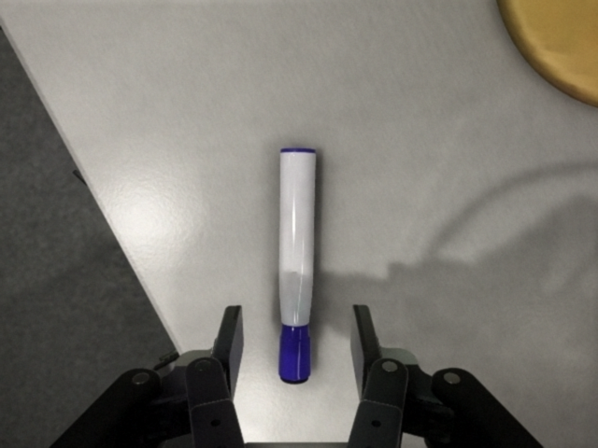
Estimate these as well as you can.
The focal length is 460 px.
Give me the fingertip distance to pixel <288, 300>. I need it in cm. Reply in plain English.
It's 5.0 cm.
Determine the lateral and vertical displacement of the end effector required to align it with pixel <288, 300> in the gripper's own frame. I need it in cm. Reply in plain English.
In the end effector's frame, pointing the fingers straight at pixel <288, 300> calls for a shift of 0.5 cm to the left and 1.6 cm down.
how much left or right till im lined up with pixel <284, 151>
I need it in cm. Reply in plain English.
Around 0.7 cm to the left.
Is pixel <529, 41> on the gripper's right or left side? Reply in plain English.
It's right for pixel <529, 41>.
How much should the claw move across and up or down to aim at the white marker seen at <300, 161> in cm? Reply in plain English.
Translate 0.1 cm to the right and 5.6 cm up.
